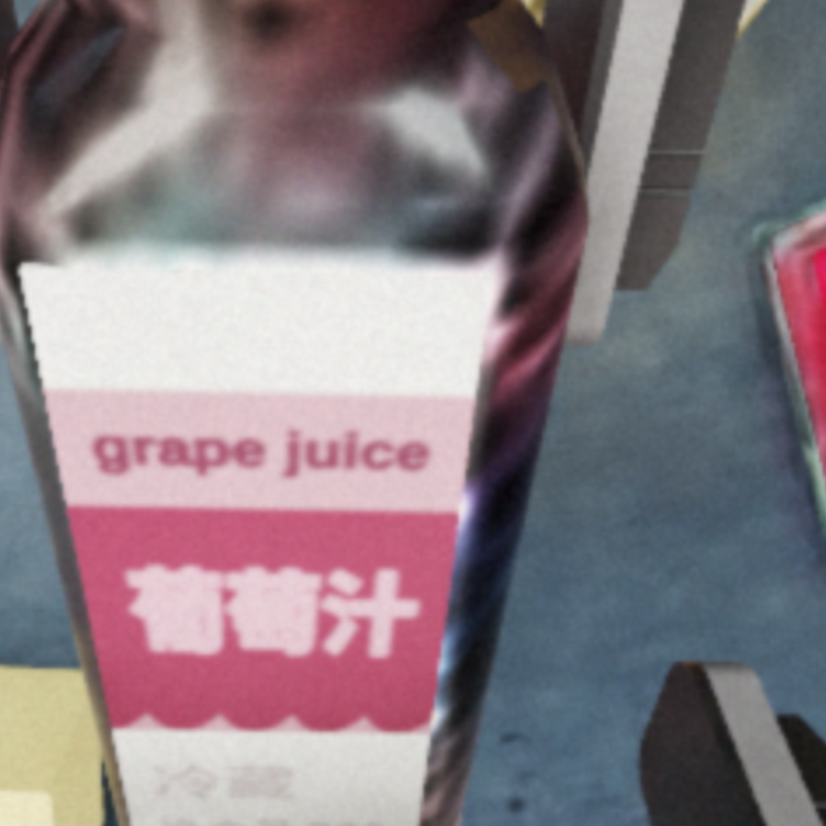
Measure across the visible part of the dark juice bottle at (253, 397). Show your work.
True size ≈ 5.3 cm
Endpoints: (14, 397), (553, 397)
Size in the image = 553 - 14 = 539 px
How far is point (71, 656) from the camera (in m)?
0.34
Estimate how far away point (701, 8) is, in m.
0.09
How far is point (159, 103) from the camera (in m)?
0.07
